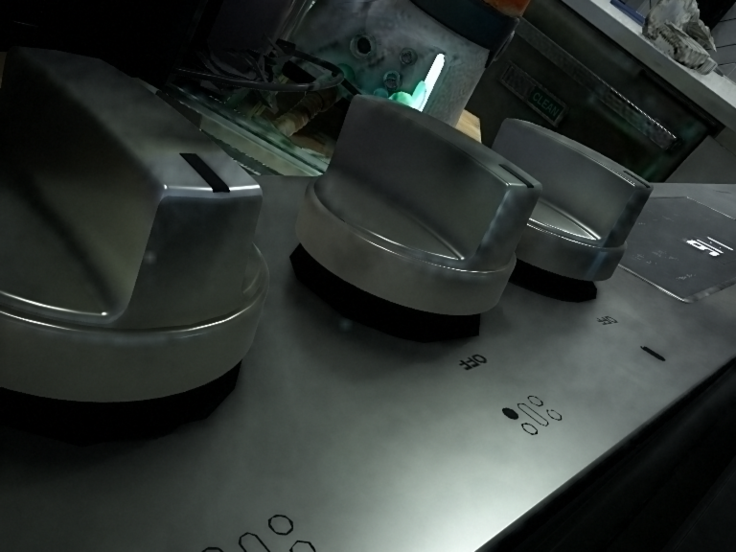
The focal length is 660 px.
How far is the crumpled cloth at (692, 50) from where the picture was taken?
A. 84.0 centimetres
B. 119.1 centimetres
B
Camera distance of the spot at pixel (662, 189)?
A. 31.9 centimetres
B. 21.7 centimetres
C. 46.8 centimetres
C
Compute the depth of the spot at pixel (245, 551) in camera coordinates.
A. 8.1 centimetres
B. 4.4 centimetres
A
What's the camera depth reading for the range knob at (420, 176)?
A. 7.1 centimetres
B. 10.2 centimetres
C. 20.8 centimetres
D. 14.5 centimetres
D
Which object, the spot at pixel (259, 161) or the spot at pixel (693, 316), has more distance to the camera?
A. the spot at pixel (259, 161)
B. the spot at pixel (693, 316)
A
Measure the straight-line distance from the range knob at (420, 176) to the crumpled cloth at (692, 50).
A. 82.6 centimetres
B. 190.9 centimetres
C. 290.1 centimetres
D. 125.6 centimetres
D
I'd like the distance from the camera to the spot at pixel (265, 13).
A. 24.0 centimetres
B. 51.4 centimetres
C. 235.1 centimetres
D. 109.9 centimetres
B
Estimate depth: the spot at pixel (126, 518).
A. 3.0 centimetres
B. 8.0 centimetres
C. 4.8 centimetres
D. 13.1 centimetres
B
